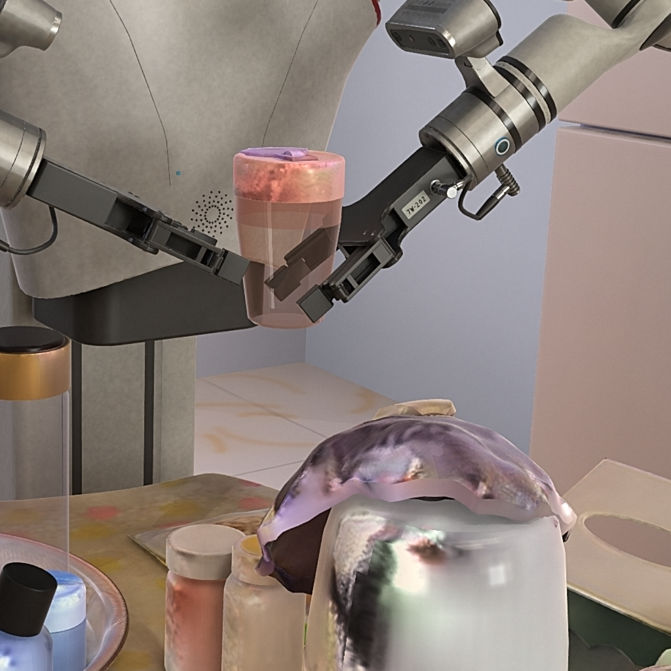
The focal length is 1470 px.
Q: Which of the pink lidded cup at pixel 284,265 or the purple cap at pixel 461,455 is the shorter distance from the camera?
1) the pink lidded cup 2) the purple cap
A: 2) the purple cap
Q: Looking at this photo, is the surface at 115,395 or the surface at 577,661 farther from where the picture was taken?
1) the surface at 115,395 2) the surface at 577,661
A: 1) the surface at 115,395
Q: how much deeper in the frame is the surface at 610,428 than the surface at 38,592
1) 107.1 centimeters 2) 44.8 centimeters 3) 165.6 centimeters 4) 69.3 centimeters
A: 3) 165.6 centimeters
Q: Depth to the surface at 633,128, please.
1) 1015.7 centimeters 2) 239.8 centimeters 3) 116.6 centimeters 4) 493.6 centimeters
A: 2) 239.8 centimeters
